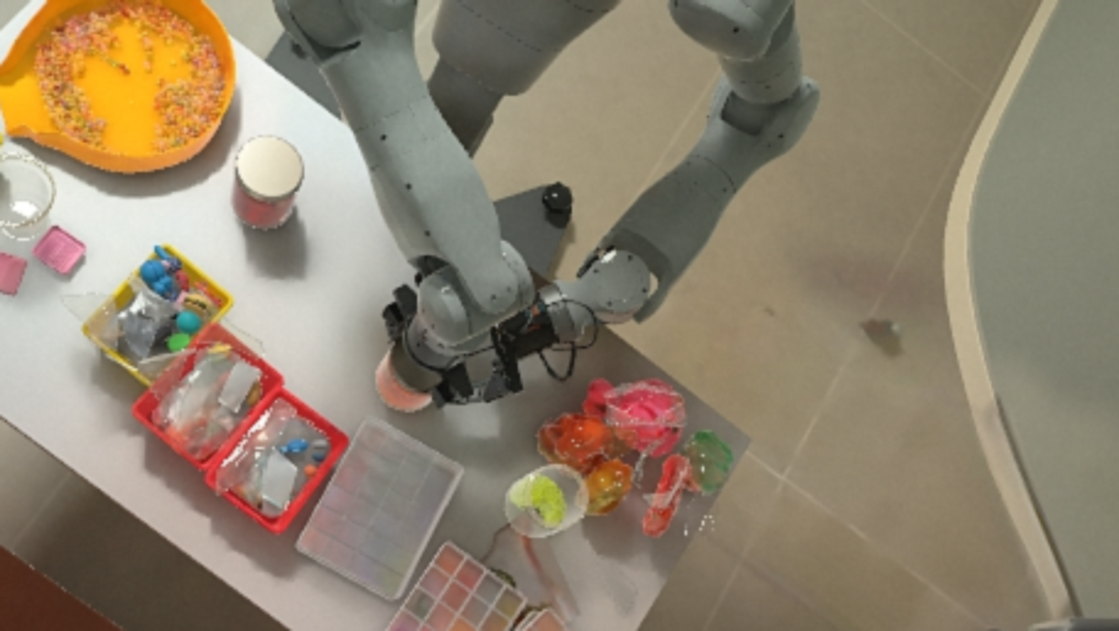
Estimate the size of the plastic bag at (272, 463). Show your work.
True size: about 12.0 cm
Edge pixels: (245, 498), (306, 421)
Apparent size = sqrt((306 - 245)^2 + (498 - 421)^2) = 98 px
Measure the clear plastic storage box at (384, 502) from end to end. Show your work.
True size: about 19.2 cm
Edge pixels: (344, 576), (418, 442)
Apparent size = sqrt((418 - 344)^2 + (576 - 442)^2) = 153 px
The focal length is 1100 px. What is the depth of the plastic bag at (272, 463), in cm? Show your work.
Depth = focal length * true size / apparent size = 1100 * 12.0 / 98 = 134.7 cm
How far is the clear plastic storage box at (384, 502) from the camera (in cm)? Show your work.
Depth = focal length * true size / apparent size = 1100 * 19.2 / 153 = 138.0 cm
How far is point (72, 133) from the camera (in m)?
1.403
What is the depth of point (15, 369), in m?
1.334
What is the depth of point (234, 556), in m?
1.348
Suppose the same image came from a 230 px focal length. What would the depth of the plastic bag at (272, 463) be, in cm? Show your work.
Depth = focal length * true size / apparent size = 230 * 12.0 / 98 = 28.2 cm
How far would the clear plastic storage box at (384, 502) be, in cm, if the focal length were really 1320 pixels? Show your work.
Depth = focal length * true size / apparent size = 1320 * 19.2 / 153 = 165.6 cm
